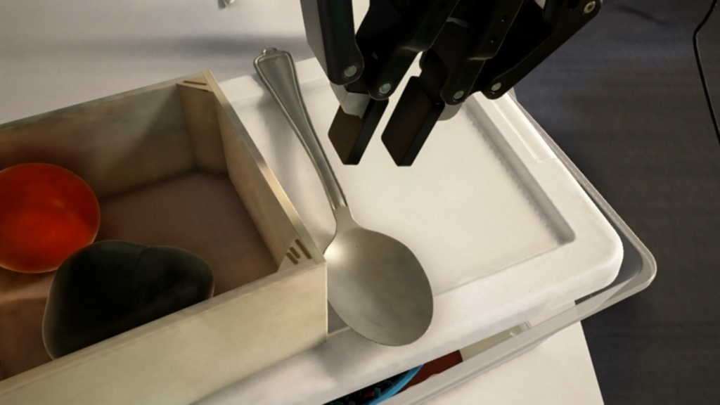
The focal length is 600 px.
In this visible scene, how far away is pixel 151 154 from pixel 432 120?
0.484 feet

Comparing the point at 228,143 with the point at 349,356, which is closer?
the point at 349,356

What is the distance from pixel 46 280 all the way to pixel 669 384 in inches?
62.33

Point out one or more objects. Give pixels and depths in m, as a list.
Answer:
- silver spoon (383,297): 0.277 m

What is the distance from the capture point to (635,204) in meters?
1.84

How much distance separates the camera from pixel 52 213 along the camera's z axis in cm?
25.0

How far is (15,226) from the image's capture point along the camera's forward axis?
244 millimetres

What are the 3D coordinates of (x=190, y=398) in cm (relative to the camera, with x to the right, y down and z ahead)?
(-6.9, 7.9, 24.1)

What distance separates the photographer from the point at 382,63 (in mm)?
224

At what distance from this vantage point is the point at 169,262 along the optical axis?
236 millimetres

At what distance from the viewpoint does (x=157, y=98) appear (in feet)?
0.94

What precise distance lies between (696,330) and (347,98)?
1670 mm

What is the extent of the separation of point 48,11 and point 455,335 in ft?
1.79

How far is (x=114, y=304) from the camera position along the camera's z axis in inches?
8.69

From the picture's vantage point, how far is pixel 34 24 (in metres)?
0.58

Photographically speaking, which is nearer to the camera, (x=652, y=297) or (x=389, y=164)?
(x=389, y=164)

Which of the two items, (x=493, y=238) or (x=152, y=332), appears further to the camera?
(x=493, y=238)

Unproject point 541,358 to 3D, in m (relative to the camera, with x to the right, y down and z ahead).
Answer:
(0.121, 0.104, 0.397)
